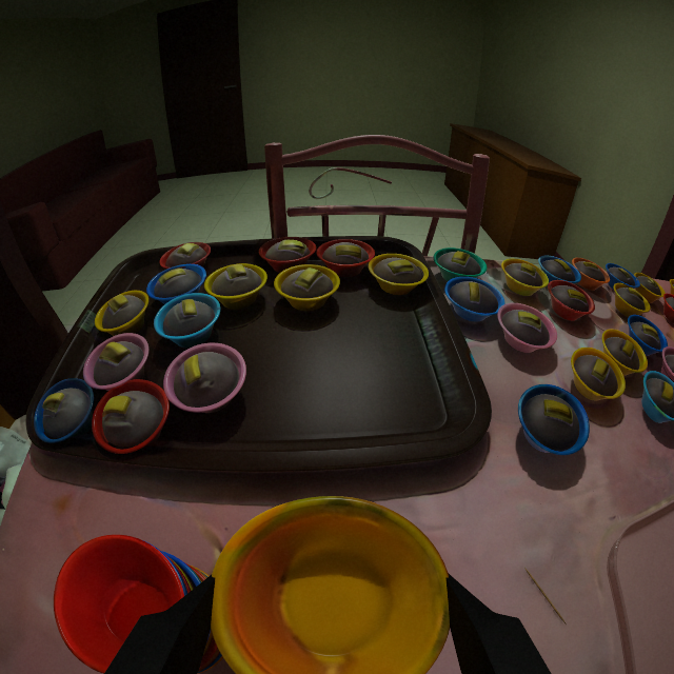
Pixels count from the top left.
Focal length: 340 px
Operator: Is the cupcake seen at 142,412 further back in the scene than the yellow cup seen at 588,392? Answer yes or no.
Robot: No
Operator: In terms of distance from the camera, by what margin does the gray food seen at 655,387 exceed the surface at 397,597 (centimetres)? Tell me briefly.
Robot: My estimate is 17.4 cm.
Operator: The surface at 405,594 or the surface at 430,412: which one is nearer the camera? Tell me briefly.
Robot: The surface at 405,594 is closest.
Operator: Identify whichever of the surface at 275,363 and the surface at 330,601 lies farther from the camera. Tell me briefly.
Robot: The more distant is the surface at 275,363.
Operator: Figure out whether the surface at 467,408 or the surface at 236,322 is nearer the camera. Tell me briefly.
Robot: The surface at 467,408 sits closer.
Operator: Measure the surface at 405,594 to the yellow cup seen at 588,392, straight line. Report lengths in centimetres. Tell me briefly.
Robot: Approximately 30.9 cm.
